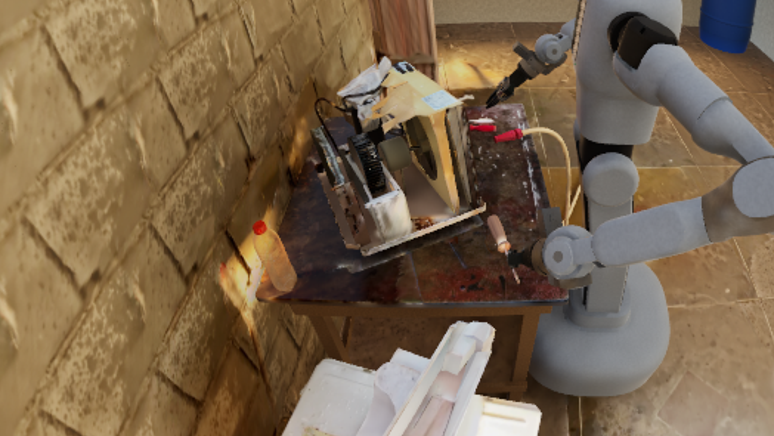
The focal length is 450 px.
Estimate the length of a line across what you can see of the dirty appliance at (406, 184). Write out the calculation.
True span ≈ 36.5 cm
Edge pixels: (377, 103), (424, 233)
Span in the image = √((424 - 377)² + (233 - 103)²) = 138 px
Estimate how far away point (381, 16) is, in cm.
236.4
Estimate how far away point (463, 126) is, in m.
1.015
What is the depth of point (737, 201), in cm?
42.4
